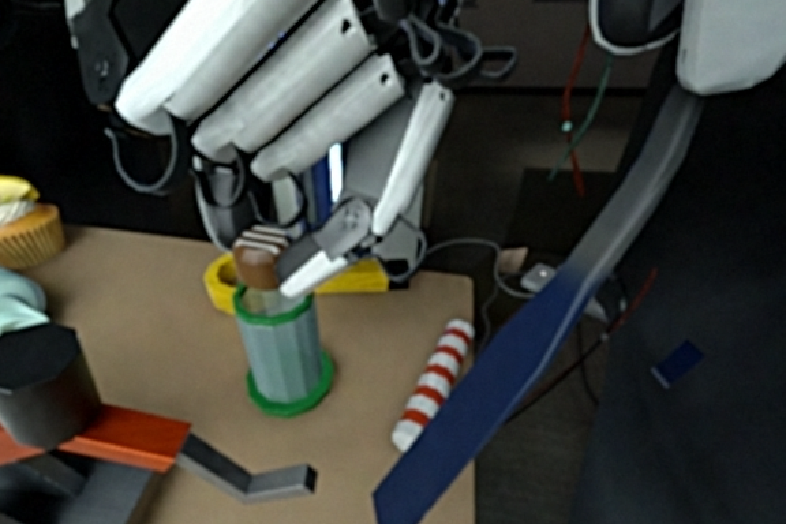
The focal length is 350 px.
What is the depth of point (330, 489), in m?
0.162
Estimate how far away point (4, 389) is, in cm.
6.6
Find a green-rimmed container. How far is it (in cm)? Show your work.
Pixel: (291, 355)
Endpoints: (247, 353), (320, 341)
Size in the image = √((320 - 247)² + (353 - 341)²) = 74 px
Actual size ≈ 3.7 cm
Distance = focal length · actual size / size in the image = 350 · 3.7 / 74 = 17.5 cm
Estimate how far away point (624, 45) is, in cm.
10.3
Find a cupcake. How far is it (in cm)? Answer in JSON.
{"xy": [6, 240], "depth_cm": 28.8}
